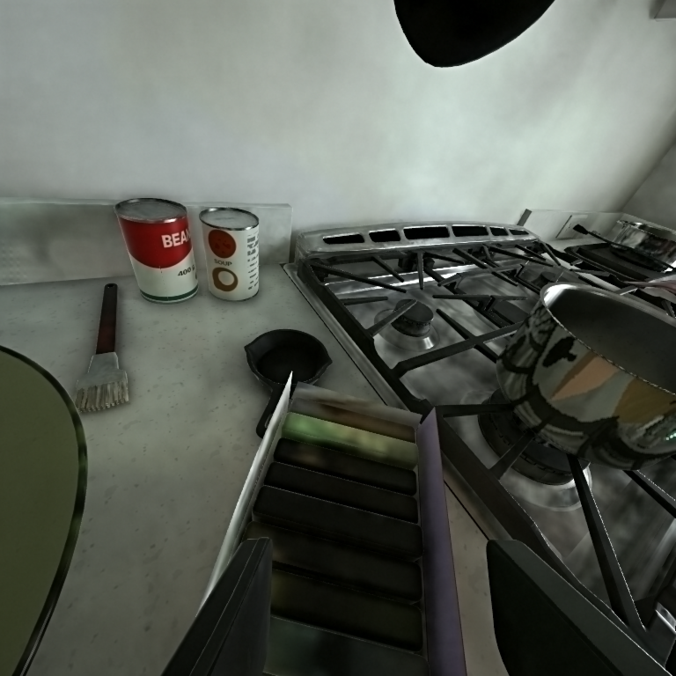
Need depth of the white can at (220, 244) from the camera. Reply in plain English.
Its depth is about 367 mm.

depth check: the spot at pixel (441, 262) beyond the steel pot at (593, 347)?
Yes.

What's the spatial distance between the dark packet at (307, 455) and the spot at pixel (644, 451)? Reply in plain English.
I'd say 275 mm.

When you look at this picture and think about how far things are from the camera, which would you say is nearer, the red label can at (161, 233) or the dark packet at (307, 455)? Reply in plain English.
It looks like the dark packet is nearer.

